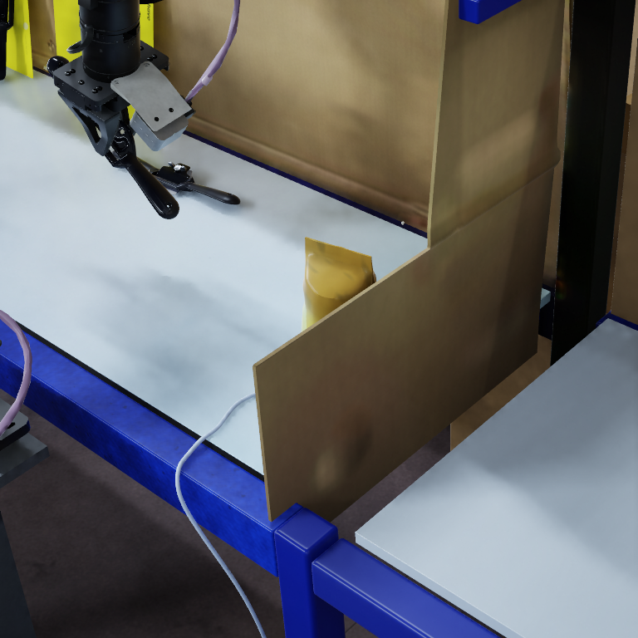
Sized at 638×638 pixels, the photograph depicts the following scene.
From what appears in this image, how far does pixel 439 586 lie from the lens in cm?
100.2

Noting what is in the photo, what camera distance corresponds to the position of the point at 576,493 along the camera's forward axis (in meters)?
1.073

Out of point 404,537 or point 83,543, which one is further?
point 83,543

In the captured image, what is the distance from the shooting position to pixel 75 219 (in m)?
1.475

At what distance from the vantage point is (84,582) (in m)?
2.012

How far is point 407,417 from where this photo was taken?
46.32 inches

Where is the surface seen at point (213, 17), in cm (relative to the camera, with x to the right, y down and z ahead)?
(-12.5, -35.7, 150.9)

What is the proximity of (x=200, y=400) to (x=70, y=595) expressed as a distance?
2.993ft

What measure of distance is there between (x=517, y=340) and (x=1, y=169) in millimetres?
697

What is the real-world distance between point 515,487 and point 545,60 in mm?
372

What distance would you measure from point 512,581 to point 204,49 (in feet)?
2.687

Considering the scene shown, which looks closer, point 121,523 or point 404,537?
point 404,537

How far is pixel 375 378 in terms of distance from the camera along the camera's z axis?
1.108 meters

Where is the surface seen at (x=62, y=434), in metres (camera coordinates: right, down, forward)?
(-0.463, 0.208, 2.302)

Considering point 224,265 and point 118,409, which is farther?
point 224,265

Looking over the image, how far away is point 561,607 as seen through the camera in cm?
97.6

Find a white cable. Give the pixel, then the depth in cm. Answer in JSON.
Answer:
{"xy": [198, 529], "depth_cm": 113.0}

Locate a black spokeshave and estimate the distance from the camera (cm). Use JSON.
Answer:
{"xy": [177, 174], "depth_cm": 151.9}

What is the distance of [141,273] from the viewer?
4.517 ft
